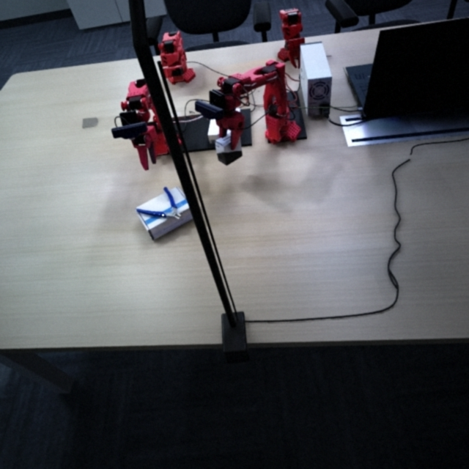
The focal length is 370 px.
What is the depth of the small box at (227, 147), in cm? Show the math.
Physical span ~ 7.0 cm
Opposite edges: (222, 137), (235, 160)
Span in pixels = sqrt((235 - 222)**2 + (160 - 137)**2) = 26 px
Depth = focal length * physical span / span in pixels = 370 * 7.0 / 26 = 99.6 cm
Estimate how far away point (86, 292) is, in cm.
89.8
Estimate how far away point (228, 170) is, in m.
1.096
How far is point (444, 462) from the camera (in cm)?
120.6
